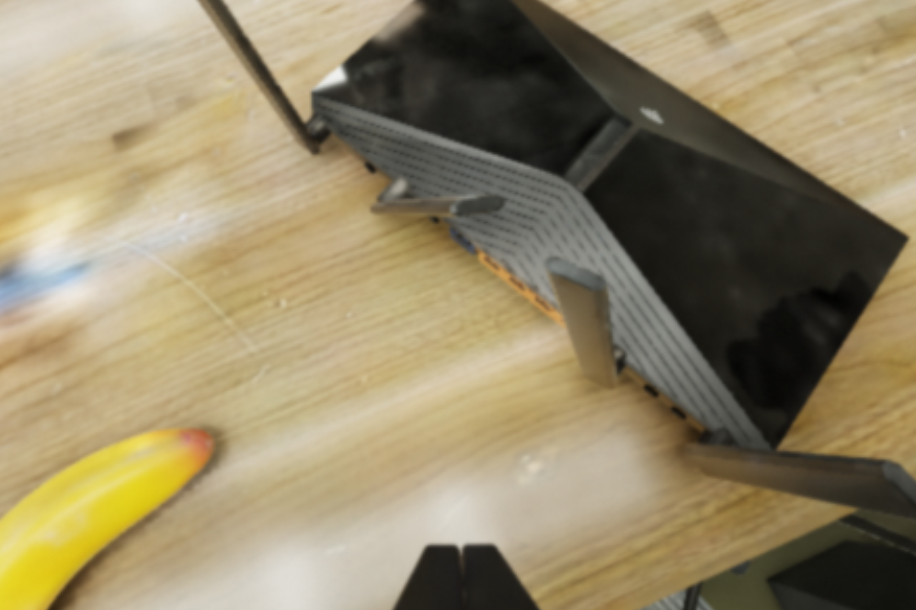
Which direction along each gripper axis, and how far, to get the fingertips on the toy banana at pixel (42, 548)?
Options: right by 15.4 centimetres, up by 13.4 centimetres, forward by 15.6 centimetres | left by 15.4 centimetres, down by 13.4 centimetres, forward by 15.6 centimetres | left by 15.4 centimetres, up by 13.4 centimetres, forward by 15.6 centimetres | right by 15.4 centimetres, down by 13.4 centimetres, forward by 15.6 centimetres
left by 15.4 centimetres, down by 13.4 centimetres, forward by 15.6 centimetres
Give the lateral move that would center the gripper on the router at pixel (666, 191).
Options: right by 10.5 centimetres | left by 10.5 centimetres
right by 10.5 centimetres
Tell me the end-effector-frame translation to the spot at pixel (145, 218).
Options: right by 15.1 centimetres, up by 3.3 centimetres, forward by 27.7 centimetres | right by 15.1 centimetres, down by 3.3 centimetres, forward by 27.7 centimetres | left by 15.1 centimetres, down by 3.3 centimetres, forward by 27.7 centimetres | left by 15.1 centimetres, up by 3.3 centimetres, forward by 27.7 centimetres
left by 15.1 centimetres, down by 3.3 centimetres, forward by 27.7 centimetres
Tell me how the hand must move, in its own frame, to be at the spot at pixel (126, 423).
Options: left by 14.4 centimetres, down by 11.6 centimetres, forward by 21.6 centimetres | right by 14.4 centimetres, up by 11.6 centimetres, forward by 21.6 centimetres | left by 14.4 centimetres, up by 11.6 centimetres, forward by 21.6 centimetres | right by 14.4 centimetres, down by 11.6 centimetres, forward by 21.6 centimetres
left by 14.4 centimetres, down by 11.6 centimetres, forward by 21.6 centimetres
